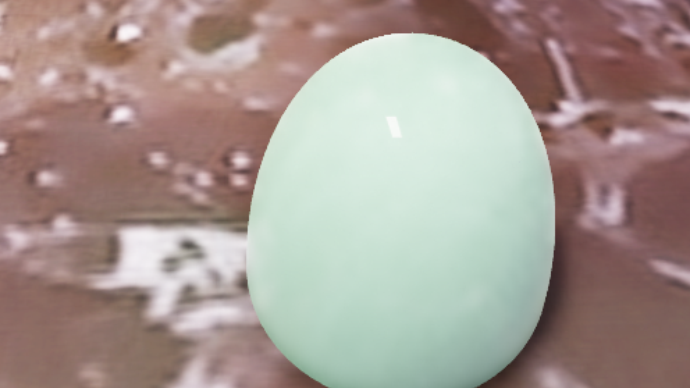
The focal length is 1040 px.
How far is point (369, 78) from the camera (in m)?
0.171
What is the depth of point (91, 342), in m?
0.196
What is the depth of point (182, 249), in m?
0.210
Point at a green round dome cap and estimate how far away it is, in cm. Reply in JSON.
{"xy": [369, 160], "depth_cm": 16.5}
